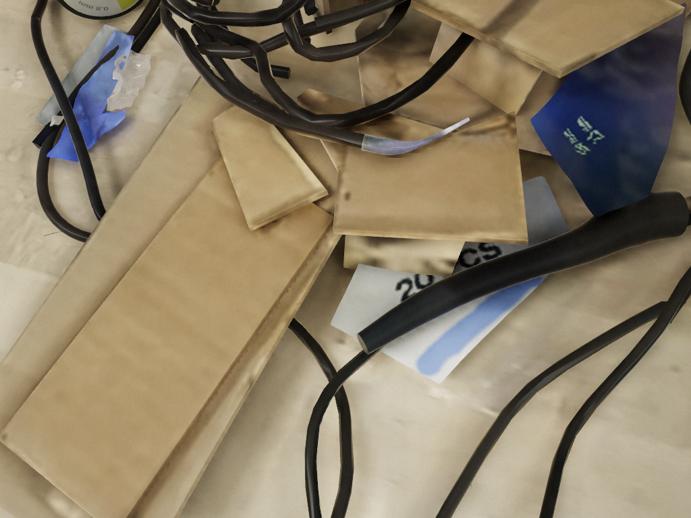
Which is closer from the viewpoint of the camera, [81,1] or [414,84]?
[414,84]

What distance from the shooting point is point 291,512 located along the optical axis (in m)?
0.245

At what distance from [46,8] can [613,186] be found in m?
0.326

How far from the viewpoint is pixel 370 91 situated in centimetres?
27.8

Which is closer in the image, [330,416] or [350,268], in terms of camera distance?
[330,416]

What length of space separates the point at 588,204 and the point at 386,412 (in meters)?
0.119

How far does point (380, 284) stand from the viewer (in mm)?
271

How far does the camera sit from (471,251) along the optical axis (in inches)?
10.71

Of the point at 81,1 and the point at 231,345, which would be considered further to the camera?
the point at 81,1

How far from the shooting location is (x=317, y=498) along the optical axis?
0.729 feet

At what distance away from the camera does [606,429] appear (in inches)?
9.83

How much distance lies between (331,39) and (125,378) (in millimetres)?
209

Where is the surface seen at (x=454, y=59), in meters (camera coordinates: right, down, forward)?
(0.045, -0.082, 0.254)

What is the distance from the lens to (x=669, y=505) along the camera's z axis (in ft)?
0.778

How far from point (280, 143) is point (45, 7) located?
187 millimetres

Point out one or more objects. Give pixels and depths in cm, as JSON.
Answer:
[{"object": "small cardboard scrap", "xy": [255, 150], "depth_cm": 26.9}, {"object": "cardboard sheet", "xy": [138, 414], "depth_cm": 22.7}, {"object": "crumpled blue tape", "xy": [96, 92], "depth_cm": 32.8}, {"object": "black rod", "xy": [669, 207], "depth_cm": 25.7}]

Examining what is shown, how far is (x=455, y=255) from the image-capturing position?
0.249 meters

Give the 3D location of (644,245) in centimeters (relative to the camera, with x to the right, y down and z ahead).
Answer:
(13.5, -0.6, 27.9)
